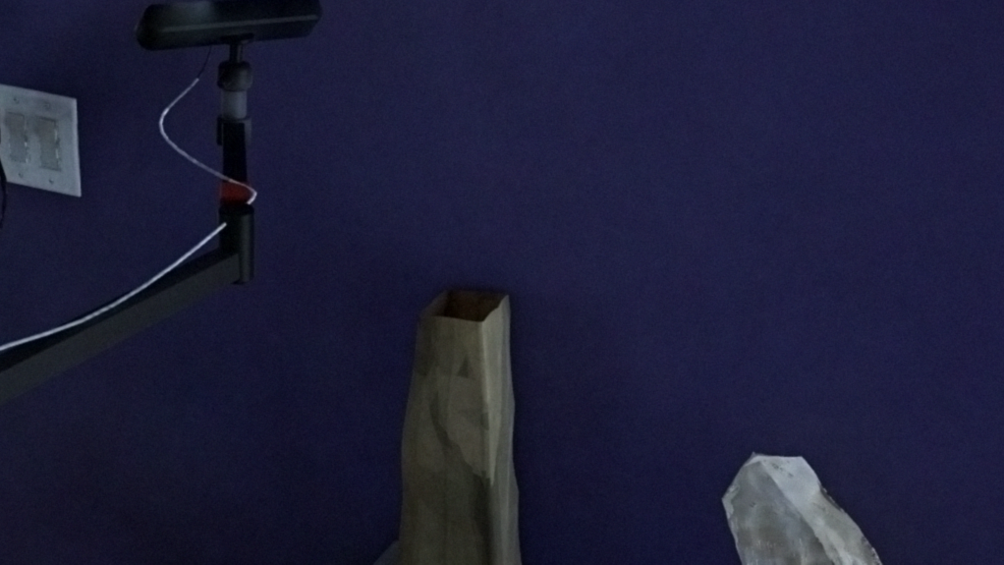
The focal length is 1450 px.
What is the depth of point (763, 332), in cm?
143.8
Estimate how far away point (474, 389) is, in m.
1.43
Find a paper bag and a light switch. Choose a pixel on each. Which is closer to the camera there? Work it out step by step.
Paper bag: pixel (451, 482), depth ≈ 148.2 cm
Light switch: pixel (25, 175), depth ≈ 179.5 cm
Comparison: 148.2 < 179.5
Closer: paper bag
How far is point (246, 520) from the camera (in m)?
1.83
